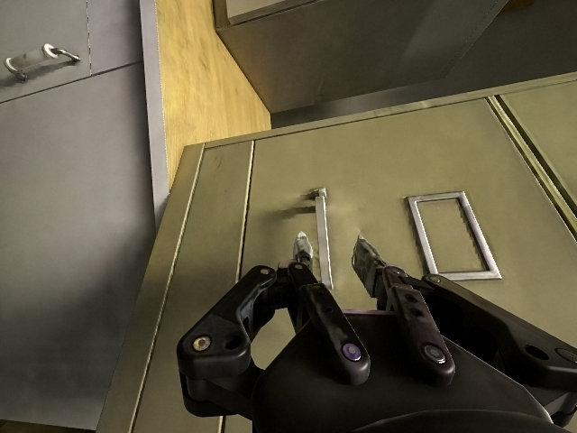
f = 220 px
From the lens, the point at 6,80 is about 0.441 m away.
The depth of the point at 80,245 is 0.391 m.
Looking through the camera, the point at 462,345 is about 0.102 m away.
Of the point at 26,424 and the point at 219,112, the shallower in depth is the point at 219,112.
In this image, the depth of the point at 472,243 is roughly 0.205 m.
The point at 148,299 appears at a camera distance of 0.255 m.
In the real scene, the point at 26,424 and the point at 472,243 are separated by 1.178 m, point to point.
